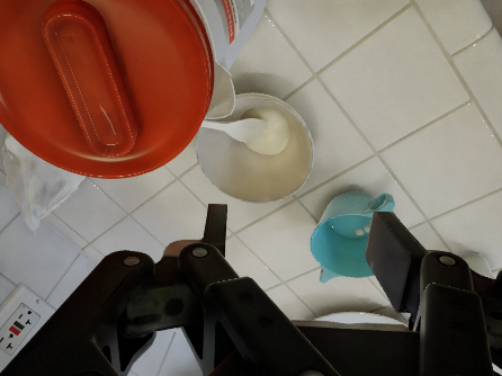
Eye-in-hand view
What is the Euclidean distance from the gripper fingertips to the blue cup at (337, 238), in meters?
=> about 0.386m
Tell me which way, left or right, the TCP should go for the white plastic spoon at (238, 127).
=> left
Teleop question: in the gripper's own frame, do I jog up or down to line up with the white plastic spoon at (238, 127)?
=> down
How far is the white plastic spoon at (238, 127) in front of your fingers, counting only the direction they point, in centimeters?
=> about 31.4cm
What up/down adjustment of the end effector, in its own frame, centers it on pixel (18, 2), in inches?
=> up 3.3in
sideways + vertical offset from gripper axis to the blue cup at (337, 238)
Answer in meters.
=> right 0.110m, down 0.173m
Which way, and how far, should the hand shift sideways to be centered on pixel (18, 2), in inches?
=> left 4.9in
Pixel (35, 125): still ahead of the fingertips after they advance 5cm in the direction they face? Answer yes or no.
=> yes
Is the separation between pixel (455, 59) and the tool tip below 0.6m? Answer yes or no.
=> yes
